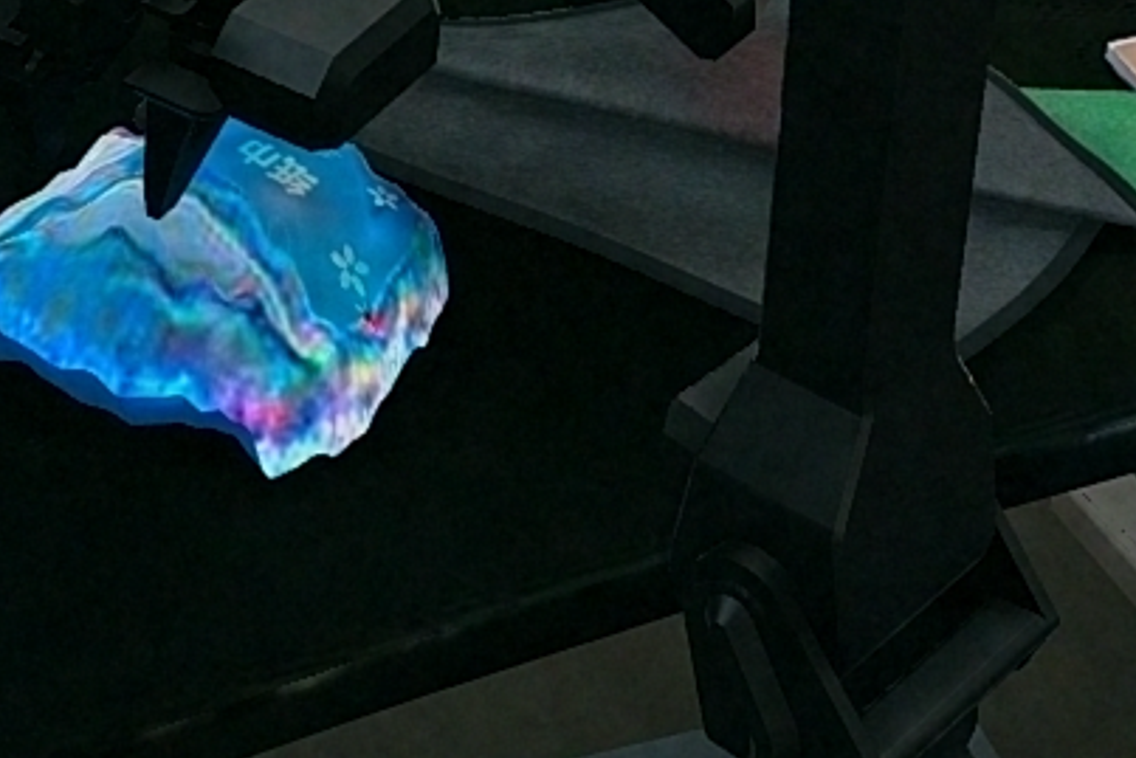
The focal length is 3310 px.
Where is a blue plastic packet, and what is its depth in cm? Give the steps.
Location: (303, 342)
Opposite edges: (37, 191), (405, 358)
Size in pixels = √((405 - 37)² + (358 - 191)²) = 404 px
Real size ≈ 13.0 cm
Depth = focal length × real size / size in pixels = 3310 × 13.0 / 404 = 106.5 cm
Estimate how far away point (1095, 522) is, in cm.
215.8
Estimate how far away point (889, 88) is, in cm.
75.9
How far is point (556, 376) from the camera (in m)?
1.070
